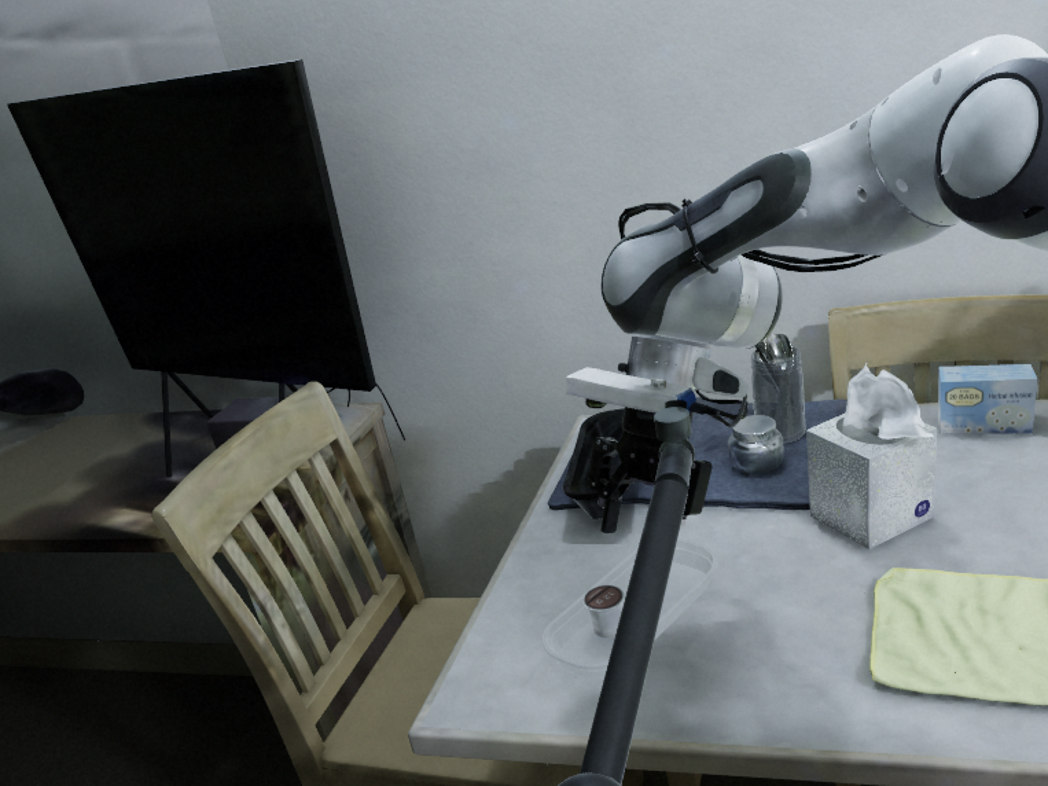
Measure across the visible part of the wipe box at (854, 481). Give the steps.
True size ~ 15.5 cm
Opposite edges: (809, 480), (935, 483)
Size in pixels = sqrt((935 - 809)**2 + (483 - 480)**2) = 126 px
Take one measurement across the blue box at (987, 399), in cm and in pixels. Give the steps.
True size ~ 10.1 cm
Opposite edges: (987, 365), (987, 433)
Size in pixels = 433 - 365 = 68 px
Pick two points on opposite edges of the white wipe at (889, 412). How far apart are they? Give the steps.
True size ~ 7.2 cm
Opposite edges: (882, 438), (900, 380)
Size in pixels = sqrt((900 - 882)**2 + (438 - 380)**2) = 61 px
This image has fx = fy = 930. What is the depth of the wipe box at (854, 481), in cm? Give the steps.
Distance = focal length * true size / size in pixels = 930 * 15.5 / 126 = 114.4 cm
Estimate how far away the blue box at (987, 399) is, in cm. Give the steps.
Distance = focal length * true size / size in pixels = 930 * 10.1 / 68 = 138.1 cm
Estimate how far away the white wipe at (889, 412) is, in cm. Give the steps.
Distance = focal length * true size / size in pixels = 930 * 7.2 / 61 = 109.8 cm
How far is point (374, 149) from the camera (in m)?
1.613
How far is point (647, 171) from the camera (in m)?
1.531
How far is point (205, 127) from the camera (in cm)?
142.2
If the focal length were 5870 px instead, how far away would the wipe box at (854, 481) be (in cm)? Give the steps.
Distance = focal length * true size / size in pixels = 5870 * 15.5 / 126 = 722.1 cm
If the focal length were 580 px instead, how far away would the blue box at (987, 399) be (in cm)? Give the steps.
Distance = focal length * true size / size in pixels = 580 * 10.1 / 68 = 86.1 cm
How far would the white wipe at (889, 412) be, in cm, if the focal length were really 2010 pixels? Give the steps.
Distance = focal length * true size / size in pixels = 2010 * 7.2 / 61 = 237.2 cm
